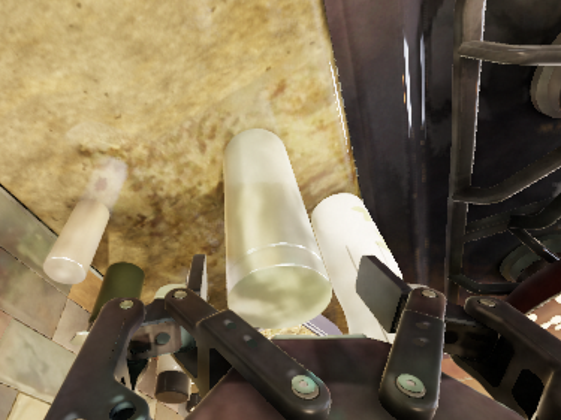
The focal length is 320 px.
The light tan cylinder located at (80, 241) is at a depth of 9 inches.
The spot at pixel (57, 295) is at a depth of 10 inches.
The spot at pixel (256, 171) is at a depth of 8 inches.
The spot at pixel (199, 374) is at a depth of 4 inches.
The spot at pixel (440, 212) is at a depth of 14 inches.
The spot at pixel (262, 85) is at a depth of 10 inches.
